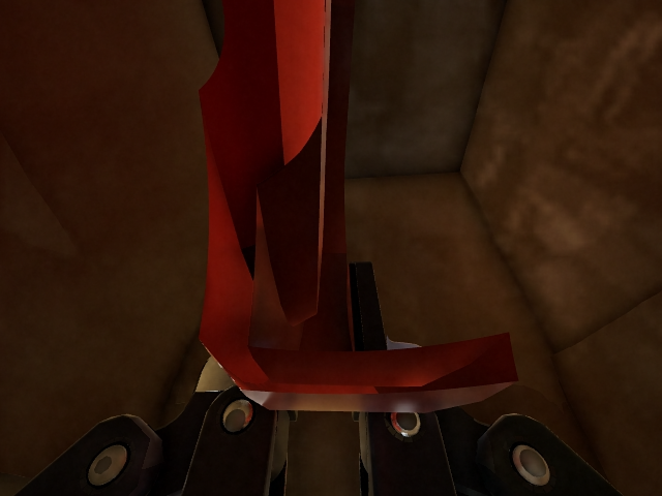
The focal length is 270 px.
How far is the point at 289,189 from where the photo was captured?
0.02 m

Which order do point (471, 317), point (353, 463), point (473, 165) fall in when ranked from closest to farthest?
1. point (353, 463)
2. point (471, 317)
3. point (473, 165)

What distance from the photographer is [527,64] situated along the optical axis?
148 millimetres

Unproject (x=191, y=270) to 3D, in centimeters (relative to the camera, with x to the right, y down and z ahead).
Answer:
(-7.1, 1.1, 14.0)

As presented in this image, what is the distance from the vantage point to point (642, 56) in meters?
0.09

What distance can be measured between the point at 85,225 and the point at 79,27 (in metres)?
0.05

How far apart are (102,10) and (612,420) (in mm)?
211

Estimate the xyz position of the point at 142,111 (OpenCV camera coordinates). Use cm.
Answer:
(-7.1, -5.2, 10.3)

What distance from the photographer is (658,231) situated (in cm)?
8.8

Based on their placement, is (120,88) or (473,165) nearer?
(120,88)

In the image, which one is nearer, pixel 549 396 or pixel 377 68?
pixel 549 396

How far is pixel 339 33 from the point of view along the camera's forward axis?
127 millimetres

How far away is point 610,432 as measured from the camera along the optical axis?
0.09m

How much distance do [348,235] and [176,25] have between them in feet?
0.46

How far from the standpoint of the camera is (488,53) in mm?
176

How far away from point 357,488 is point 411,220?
0.501 ft

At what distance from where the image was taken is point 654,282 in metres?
0.09

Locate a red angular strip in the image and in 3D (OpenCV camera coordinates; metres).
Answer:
[265,140], at (-0.004, -0.007, 0.018)
